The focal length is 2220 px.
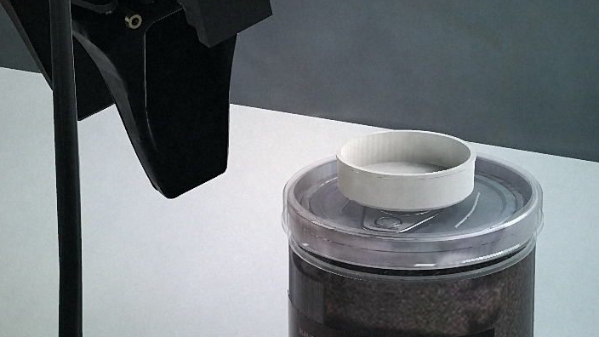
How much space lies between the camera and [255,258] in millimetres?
899

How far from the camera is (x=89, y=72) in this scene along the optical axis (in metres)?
0.67

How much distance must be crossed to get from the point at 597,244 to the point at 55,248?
223mm

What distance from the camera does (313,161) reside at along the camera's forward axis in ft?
3.30

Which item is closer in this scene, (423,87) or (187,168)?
(187,168)

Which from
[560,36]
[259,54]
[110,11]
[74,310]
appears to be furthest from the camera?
[259,54]

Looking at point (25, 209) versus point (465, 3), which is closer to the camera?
point (25, 209)

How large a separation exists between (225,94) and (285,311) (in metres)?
0.24

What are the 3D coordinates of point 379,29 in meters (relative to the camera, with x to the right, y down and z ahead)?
(0.045, -0.079, 1.265)

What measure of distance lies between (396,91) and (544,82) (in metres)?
0.09

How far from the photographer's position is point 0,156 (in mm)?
1015

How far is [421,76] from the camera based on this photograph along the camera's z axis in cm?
126.2

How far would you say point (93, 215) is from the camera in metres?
0.94

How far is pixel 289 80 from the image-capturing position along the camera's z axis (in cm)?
130.3

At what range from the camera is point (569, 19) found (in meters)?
1.21

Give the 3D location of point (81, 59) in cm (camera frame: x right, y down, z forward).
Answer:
(-6.5, -3.2, 66.3)

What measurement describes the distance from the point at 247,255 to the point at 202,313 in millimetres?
59

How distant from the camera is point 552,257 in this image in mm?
897

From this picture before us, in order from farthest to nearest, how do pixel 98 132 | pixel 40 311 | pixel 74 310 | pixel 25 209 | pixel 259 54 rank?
pixel 259 54
pixel 98 132
pixel 25 209
pixel 40 311
pixel 74 310

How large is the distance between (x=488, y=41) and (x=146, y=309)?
17.12 inches

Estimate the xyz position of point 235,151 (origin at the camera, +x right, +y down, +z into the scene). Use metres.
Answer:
(-0.030, -0.008, 1.018)

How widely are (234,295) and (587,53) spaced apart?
0.41m

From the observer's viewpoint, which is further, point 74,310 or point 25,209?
point 25,209
